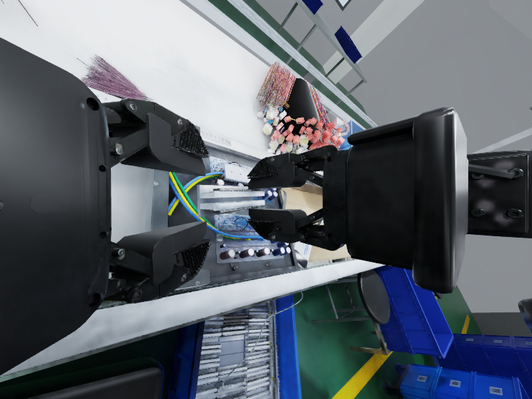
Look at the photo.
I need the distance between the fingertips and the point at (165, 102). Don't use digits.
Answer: three hundred sixty-five millimetres
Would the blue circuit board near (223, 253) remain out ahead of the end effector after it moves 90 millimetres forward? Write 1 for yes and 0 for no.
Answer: 1
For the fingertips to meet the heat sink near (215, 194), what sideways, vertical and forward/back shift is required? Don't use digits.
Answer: right by four millimetres, then up by four millimetres, then forward by eighteen millimetres
